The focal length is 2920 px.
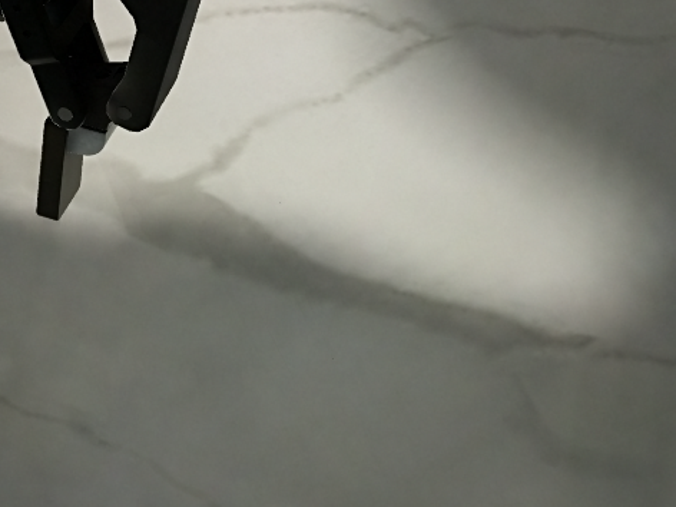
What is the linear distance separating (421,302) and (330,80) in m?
0.112

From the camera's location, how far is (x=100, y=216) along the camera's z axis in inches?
39.52

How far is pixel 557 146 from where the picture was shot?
41.09 inches

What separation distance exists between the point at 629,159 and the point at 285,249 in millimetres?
133

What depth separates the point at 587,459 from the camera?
94.4 centimetres

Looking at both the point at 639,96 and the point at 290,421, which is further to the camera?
the point at 639,96

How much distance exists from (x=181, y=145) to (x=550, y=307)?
0.477ft

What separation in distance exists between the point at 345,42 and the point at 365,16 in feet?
0.055

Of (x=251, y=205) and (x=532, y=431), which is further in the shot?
(x=251, y=205)

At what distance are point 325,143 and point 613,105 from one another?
108 mm

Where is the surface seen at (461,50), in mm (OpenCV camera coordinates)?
(46, -75, 1076)

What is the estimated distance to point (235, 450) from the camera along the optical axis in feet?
3.071

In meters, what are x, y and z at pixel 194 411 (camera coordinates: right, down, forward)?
(-0.047, 0.051, 0.946)

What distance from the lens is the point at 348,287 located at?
0.989 m

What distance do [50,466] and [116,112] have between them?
0.125 metres

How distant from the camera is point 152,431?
0.939 metres

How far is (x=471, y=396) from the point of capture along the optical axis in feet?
3.147

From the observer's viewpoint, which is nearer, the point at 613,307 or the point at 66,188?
the point at 66,188

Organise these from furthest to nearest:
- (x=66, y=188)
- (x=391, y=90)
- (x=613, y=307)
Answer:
1. (x=391, y=90)
2. (x=613, y=307)
3. (x=66, y=188)

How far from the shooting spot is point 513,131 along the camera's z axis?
104.8 centimetres

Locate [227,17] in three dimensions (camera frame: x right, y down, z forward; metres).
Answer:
(-0.041, -0.087, 1.079)

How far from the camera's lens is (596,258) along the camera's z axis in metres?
1.007

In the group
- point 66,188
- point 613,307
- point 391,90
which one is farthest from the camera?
point 391,90
